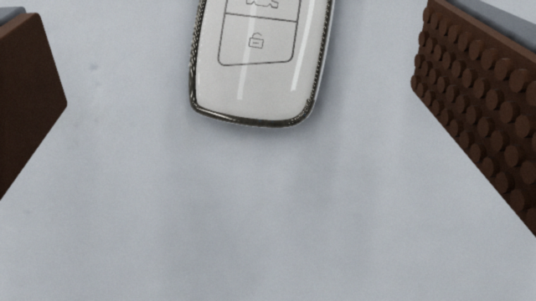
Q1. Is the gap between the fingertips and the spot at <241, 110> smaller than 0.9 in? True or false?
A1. False

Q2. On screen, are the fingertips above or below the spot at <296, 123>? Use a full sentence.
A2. In the image, the fingertips are above the spot at <296, 123>.

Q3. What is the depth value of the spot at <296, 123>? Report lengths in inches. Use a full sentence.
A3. The distance between the lens and the spot at <296, 123> is 5.2 in.

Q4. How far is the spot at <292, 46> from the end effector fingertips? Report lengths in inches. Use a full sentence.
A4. The straight-line distance between the gripper tips and the spot at <292, 46> is 1.1 in.

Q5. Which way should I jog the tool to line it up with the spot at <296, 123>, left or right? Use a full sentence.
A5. To grasp the spot at <296, 123>, the jaws have to slide right.

